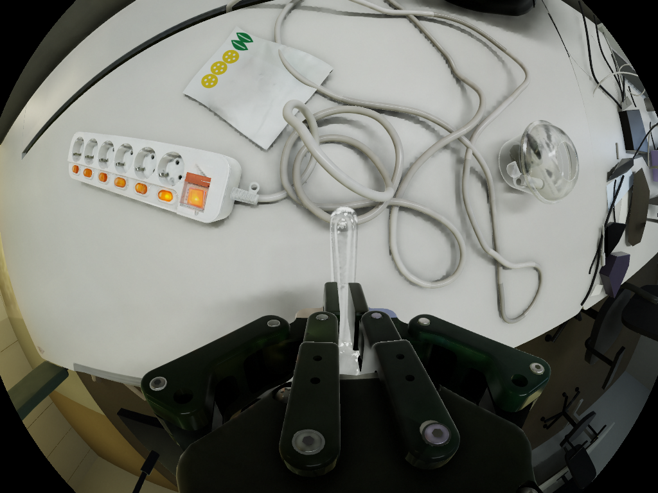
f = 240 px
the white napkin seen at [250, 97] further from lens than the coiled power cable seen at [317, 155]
yes
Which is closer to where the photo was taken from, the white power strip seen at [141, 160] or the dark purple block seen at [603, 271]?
the white power strip
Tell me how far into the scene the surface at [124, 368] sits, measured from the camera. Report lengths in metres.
roughly 0.325 meters
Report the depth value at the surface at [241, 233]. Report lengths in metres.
roughly 0.272 meters
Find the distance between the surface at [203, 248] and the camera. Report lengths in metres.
roughly 0.275 meters
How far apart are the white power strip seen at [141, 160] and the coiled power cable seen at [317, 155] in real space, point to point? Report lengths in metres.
roughly 0.232 meters
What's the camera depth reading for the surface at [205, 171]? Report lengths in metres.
roughly 0.217 meters
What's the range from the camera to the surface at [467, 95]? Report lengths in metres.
roughly 0.236 meters
